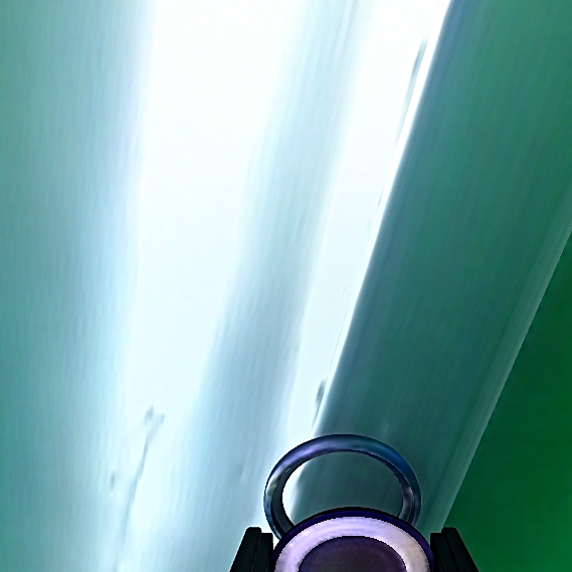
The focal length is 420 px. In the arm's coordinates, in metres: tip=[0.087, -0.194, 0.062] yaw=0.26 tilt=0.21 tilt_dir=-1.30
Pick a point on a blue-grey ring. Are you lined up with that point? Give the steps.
Blue-grey ring: at (292, 460)
Going straight down, the gripper lands at: (348, 498)
Error right in the picture ≈ -0.018 m
Error up in the picture ≈ 0.019 m
Picture right, in the arm's axes = (cos(yaw), sin(yaw)) = (cos(0.26), sin(0.26)) = (0.966, 0.257)
Picture up, in the arm's axes = (-sin(yaw), cos(yaw)) = (-0.257, 0.966)
Move = error right · picture right + error up · picture up = -0.018 · (0.966, 0.257) + 0.019 · (-0.257, 0.966) = (-0.022, 0.014) m
New position = tip + move = (0.087, -0.194) + (-0.022, 0.014) = (0.065, -0.180) m
Distance to move = √((-0.022)² + 0.014²) = 0.026 m
Lined up (within 0.02 m)? 0.026 ≥ 0.02, so no
